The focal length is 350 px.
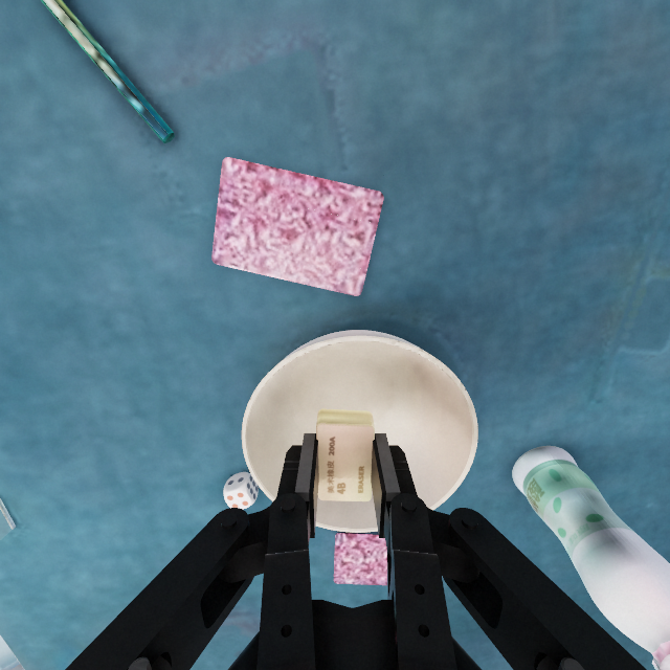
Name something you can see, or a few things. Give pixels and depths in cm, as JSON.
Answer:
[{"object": "cream eraser block", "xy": [337, 444], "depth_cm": 15.1}, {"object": "pink patterned rectangle", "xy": [302, 250], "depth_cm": 19.2}, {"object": "white bottle", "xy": [640, 586], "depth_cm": 15.3}, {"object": "green patterned pencil", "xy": [87, 43], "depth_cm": 15.6}]

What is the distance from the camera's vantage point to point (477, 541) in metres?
0.104

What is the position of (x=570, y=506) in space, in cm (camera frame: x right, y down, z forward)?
(13.3, 9.7, 19.7)

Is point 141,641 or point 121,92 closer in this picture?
point 141,641

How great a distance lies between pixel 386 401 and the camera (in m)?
0.221

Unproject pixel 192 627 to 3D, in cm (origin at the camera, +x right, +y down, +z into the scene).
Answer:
(-3.8, 7.8, 9.3)

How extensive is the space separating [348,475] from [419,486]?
0.206 feet

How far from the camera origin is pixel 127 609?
87 mm

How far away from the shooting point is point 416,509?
0.115m

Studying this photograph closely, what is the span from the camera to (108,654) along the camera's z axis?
0.256ft

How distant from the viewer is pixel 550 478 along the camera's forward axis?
0.214m

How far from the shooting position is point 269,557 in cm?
9.5

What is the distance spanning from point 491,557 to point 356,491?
70 mm

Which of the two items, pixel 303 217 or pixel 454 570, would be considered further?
pixel 303 217

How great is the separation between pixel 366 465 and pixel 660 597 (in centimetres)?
13.5

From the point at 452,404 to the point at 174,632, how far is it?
145mm

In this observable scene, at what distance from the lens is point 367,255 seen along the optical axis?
0.192 metres

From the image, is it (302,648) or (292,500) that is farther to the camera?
(292,500)
